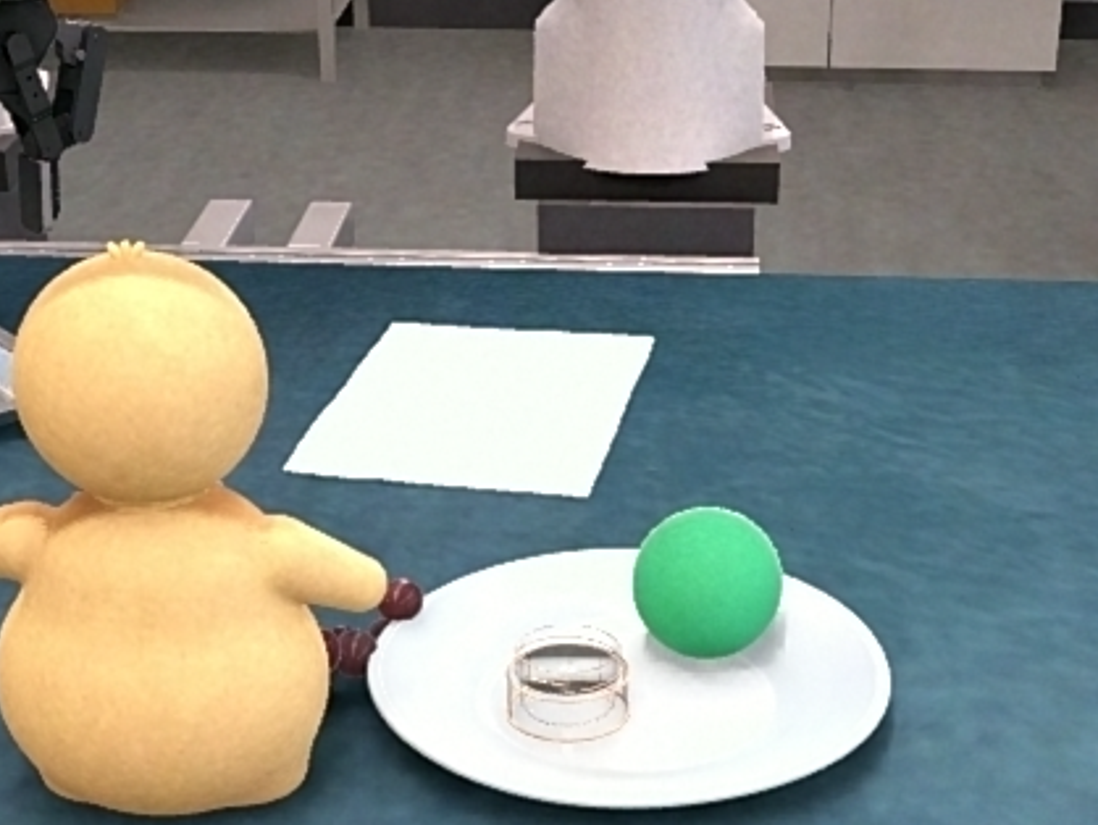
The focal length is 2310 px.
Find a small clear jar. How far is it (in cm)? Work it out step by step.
Location: (521, 705)
Edge pixels: (507, 701), (627, 701)
Apparent span = 627 − 507 = 120 px
True span ≈ 4.6 cm
Depth = focal length × true span ÷ apparent span = 2310 × 4.6 ÷ 120 = 88.5 cm
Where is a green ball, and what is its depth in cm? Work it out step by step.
Location: (689, 605)
Edge pixels: (654, 635), (761, 528)
Apparent span = √((761 − 654)² + (635 − 528)²) = 151 px
True span ≈ 6.0 cm
Depth = focal length × true span ÷ apparent span = 2310 × 6.0 ÷ 151 = 91.8 cm
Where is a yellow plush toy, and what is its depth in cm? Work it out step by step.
Location: (122, 608)
Edge pixels: (23, 321), (274, 798)
Apparent span = √((274 − 23)² + (798 − 321)²) = 539 px
True span ≈ 18.9 cm
Depth = focal length × true span ÷ apparent span = 2310 × 18.9 ÷ 539 = 81.0 cm
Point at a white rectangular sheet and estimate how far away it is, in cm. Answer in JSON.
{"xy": [476, 392], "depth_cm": 119.3}
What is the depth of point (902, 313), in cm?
130.6
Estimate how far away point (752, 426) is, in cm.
116.0
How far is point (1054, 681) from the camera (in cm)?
92.9
